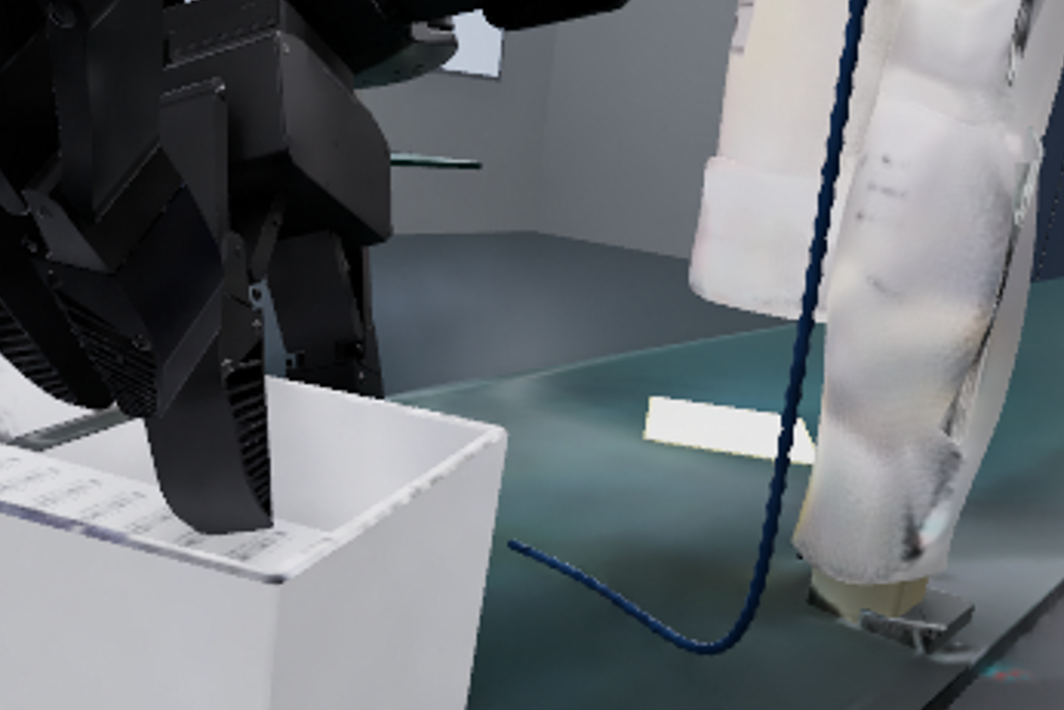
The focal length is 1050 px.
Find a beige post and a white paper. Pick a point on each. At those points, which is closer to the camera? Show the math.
Beige post: at (828, 591), depth ≈ 39.9 cm
White paper: at (671, 428), depth ≈ 62.5 cm
Compare the depths: 39.9 < 62.5
Closer: beige post
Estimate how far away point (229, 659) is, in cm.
18.9
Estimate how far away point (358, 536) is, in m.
0.209
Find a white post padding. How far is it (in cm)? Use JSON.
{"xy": [921, 170], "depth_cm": 35.1}
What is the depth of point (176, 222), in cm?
21.5
